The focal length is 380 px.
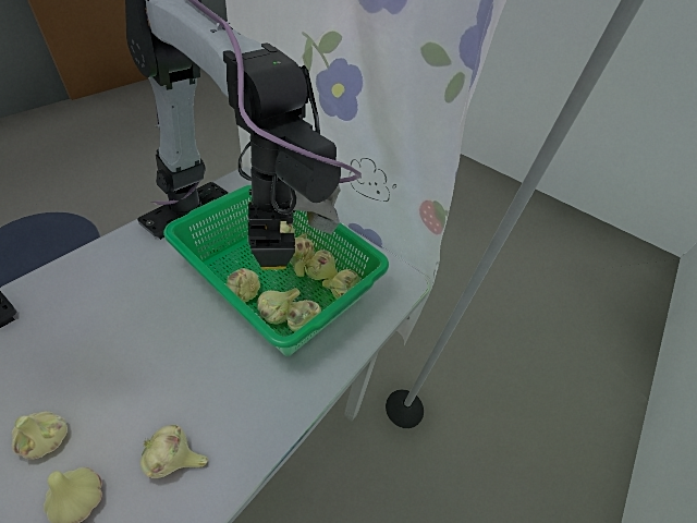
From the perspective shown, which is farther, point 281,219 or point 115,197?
point 115,197

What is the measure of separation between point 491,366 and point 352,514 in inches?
30.36

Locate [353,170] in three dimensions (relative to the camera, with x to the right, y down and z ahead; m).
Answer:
(0.006, -0.109, 0.460)

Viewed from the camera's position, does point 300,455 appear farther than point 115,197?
No

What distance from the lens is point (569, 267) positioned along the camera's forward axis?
2.004m

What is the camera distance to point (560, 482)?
1.289 meters

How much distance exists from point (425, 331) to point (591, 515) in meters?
0.796

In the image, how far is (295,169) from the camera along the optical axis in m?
0.444

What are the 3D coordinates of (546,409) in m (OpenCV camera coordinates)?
(0.750, 0.560, 1.459)

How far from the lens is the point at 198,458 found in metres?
0.544

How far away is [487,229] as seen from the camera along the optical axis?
7.016ft

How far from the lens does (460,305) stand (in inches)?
36.12

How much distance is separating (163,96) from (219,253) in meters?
0.318

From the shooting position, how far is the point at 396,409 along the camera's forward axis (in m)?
1.381

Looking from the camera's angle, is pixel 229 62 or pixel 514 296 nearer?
pixel 229 62

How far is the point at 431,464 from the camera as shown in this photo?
1281 millimetres

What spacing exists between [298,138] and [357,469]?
3.775ft
